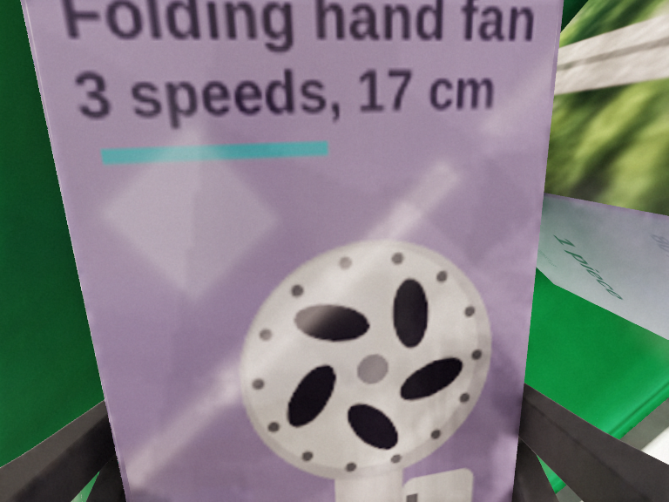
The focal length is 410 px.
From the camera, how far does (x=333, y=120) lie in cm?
6.3

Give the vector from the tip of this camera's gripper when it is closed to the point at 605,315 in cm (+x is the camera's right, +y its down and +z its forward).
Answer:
(11.5, -1.0, 6.1)

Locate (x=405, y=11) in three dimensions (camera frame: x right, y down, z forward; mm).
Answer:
(11, -36, 61)

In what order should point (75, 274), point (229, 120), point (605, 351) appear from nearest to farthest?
point (229, 120)
point (75, 274)
point (605, 351)

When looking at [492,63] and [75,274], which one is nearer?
[492,63]

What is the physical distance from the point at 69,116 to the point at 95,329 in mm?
32

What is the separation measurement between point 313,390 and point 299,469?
0.056 ft

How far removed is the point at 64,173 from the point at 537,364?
0.174m

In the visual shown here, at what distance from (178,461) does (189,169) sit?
0.052 meters

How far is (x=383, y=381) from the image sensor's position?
0.077 m

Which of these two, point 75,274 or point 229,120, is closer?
point 229,120

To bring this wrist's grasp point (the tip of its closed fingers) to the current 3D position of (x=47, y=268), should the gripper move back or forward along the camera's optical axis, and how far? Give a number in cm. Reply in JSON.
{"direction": "forward", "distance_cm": 1.8}

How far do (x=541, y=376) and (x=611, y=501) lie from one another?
11.7 cm

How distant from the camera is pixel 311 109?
0.062 m

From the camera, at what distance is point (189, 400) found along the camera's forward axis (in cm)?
7.1

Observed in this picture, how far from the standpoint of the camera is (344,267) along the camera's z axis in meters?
0.070

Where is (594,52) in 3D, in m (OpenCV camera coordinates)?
(0.068, -0.051, 0.107)

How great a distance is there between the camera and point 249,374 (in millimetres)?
72

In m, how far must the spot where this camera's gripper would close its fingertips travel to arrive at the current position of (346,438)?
0.029

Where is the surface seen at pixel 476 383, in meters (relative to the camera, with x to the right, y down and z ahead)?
(0.028, 0.026, 0.082)

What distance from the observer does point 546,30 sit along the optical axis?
6.6 centimetres

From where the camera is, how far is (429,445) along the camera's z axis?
83 millimetres

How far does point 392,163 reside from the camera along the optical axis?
0.067 m

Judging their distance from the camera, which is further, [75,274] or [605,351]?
[605,351]

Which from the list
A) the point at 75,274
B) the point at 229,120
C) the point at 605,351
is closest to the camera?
the point at 229,120

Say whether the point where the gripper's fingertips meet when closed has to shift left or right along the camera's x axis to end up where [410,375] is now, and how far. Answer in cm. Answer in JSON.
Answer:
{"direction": "right", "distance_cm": 1.8}
